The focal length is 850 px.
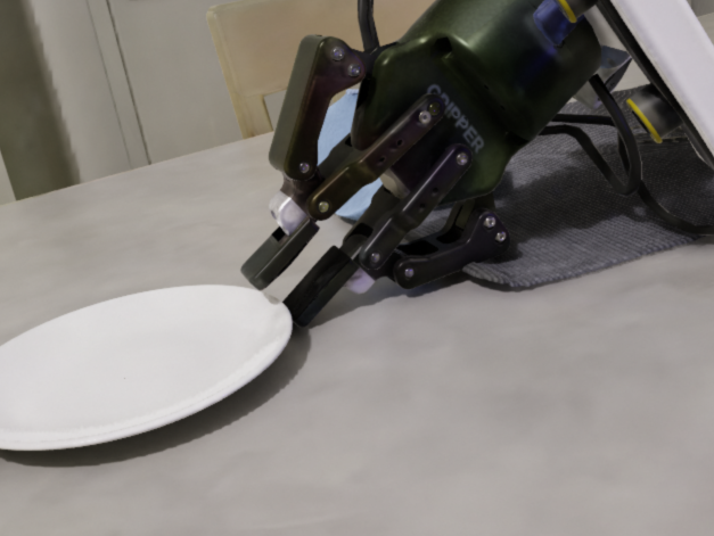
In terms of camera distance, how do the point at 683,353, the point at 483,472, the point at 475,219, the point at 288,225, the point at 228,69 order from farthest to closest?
1. the point at 228,69
2. the point at 475,219
3. the point at 288,225
4. the point at 683,353
5. the point at 483,472

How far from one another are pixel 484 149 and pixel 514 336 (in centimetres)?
9.2

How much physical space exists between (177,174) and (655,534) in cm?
58.1

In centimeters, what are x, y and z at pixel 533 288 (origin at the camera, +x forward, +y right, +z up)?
(37.5, 7.8, -0.9)

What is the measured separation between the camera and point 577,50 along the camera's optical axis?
0.353 m

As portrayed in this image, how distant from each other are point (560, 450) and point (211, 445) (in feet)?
0.390

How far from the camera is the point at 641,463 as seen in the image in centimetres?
24.5

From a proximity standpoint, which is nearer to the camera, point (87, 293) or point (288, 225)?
point (288, 225)

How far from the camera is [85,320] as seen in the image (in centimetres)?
39.9

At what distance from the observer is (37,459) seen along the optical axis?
12.05 inches

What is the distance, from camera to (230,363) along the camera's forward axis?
341 mm

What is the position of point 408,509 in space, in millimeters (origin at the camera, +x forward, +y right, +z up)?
(243, 15, -69)

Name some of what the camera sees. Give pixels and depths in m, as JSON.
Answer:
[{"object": "white plate", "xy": [87, 371], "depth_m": 0.363}]

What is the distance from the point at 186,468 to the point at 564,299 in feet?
0.564

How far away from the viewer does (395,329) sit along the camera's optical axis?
0.359 meters

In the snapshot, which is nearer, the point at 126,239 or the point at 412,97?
the point at 412,97

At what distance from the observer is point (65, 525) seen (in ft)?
0.866

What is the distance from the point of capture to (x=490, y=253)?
1.288 feet
